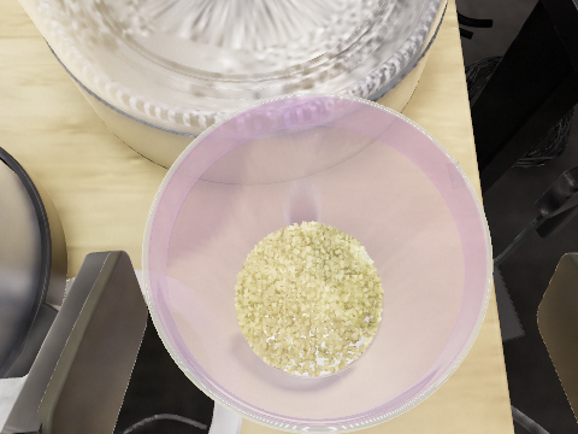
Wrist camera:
Check whether the width of the millet at (347,301) is under 1.4 in. (Y/N)
Y.
What's the range from the camera to the millet at (347,301)? A rough figure will do.
Around 7 in.
How far back from the lens is the pink cup? A rough figure will do.
Around 5 in.
Tell me how far it is between the millet at (347,301) and the pink cup at (211,203). A rough figure will do.
Around 3 in.
